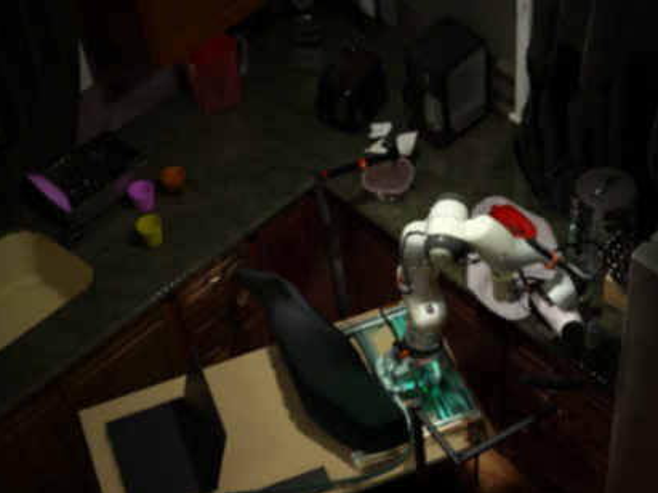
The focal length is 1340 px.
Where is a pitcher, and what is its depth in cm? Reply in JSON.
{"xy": [220, 90], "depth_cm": 478.6}
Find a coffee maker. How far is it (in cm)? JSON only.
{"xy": [442, 66], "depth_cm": 443.4}
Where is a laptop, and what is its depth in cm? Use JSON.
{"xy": [164, 452], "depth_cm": 406.2}
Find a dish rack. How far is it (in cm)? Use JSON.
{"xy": [111, 194], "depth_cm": 452.8}
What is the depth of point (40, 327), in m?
4.270
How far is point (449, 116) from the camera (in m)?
4.591
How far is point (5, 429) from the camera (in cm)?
416.7
